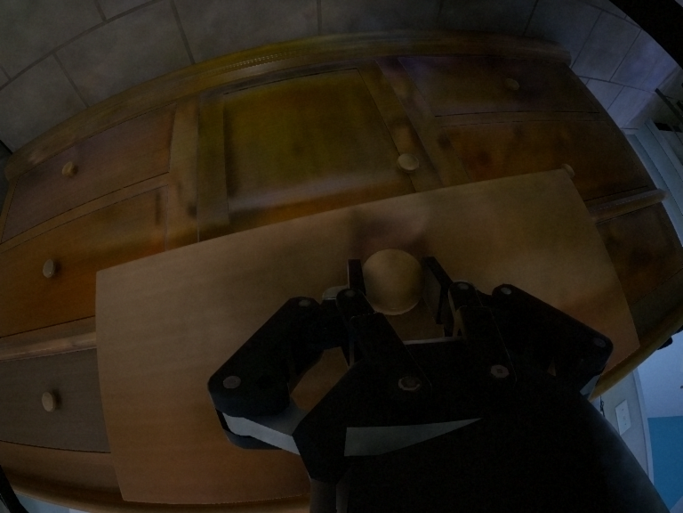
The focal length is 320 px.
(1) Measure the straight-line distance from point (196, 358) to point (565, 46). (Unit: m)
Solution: 1.269 meters
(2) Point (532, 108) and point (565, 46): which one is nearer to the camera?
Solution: point (532, 108)
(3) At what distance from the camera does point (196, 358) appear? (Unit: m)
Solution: 0.171 meters
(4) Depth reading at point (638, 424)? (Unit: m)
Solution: 0.677 meters
